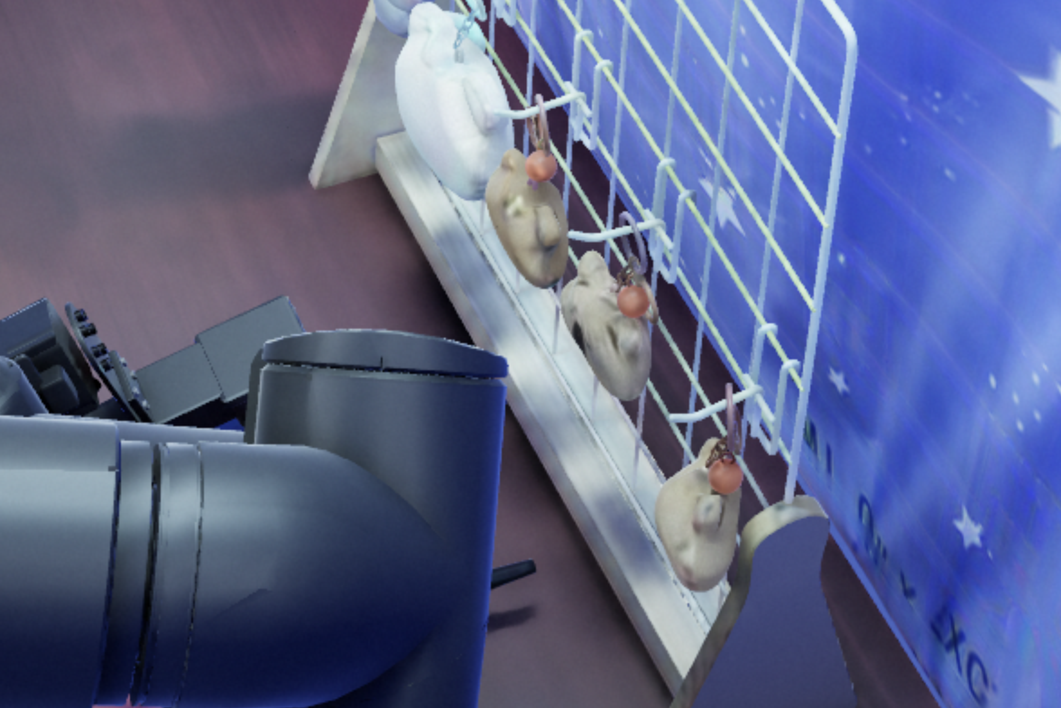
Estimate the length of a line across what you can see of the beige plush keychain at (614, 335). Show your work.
True size ~ 7.3 cm
Endpoints: (597, 251), (628, 400)
Apparent size = sqrt((628 - 597)**2 + (400 - 251)**2) = 152 px
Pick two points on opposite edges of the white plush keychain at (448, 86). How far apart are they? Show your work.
True size ~ 11.2 cm
Endpoints: (427, 1), (477, 200)
Apparent size = sqrt((477 - 427)**2 + (200 - 1)**2) = 205 px
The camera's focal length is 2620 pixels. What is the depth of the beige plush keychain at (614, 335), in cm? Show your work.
Depth = focal length * true size / apparent size = 2620 * 7.3 / 152 = 125.8 cm
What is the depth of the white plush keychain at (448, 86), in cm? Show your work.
Depth = focal length * true size / apparent size = 2620 * 11.2 / 205 = 143.1 cm
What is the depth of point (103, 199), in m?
1.53
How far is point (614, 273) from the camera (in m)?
1.53
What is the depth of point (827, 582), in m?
1.38
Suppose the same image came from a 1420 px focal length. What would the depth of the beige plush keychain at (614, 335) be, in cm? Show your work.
Depth = focal length * true size / apparent size = 1420 * 7.3 / 152 = 68.2 cm
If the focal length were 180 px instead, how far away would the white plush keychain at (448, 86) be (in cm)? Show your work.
Depth = focal length * true size / apparent size = 180 * 11.2 / 205 = 9.8 cm
